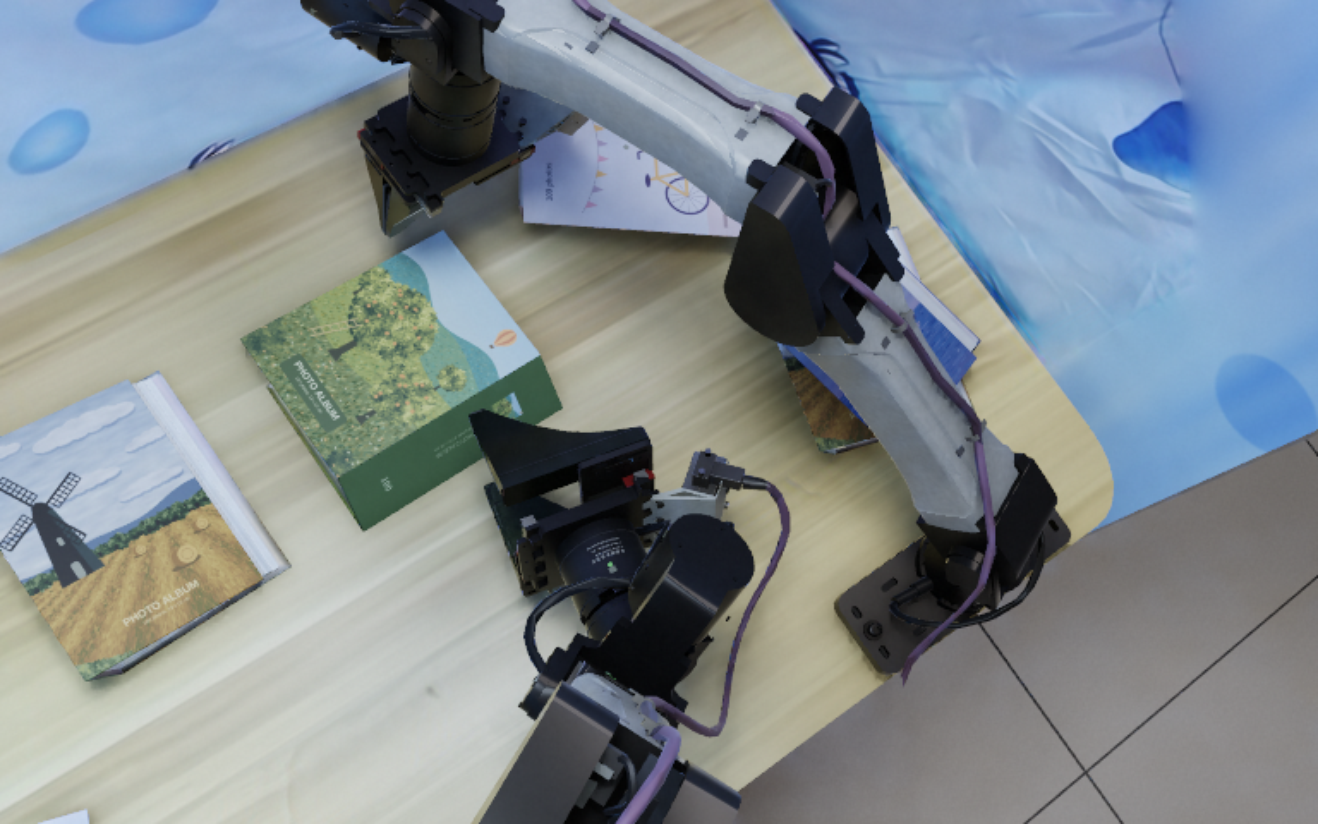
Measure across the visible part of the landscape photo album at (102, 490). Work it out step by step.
Actual span ~ 17.7 cm
Endpoints: (53, 413), (192, 629)
Span in pixels = sqrt((192 - 53)**2 + (629 - 413)**2) = 257 px
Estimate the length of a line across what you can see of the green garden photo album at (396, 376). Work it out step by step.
Actual span ~ 18.0 cm
Endpoints: (298, 437), (505, 309)
Span in pixels = sqrt((505 - 298)**2 + (437 - 309)**2) = 243 px
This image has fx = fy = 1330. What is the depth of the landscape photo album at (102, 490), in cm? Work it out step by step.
Depth = focal length * actual span / span in pixels = 1330 * 17.7 / 257 = 91.6 cm
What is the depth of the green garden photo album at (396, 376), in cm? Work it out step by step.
Depth = focal length * actual span / span in pixels = 1330 * 18.0 / 243 = 98.5 cm
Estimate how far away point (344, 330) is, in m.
0.987
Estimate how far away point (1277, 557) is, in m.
1.971
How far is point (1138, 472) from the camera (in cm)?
113.7
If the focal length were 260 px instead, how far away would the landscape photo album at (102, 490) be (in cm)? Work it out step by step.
Depth = focal length * actual span / span in pixels = 260 * 17.7 / 257 = 17.9 cm
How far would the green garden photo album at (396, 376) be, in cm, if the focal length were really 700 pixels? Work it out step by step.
Depth = focal length * actual span / span in pixels = 700 * 18.0 / 243 = 51.9 cm
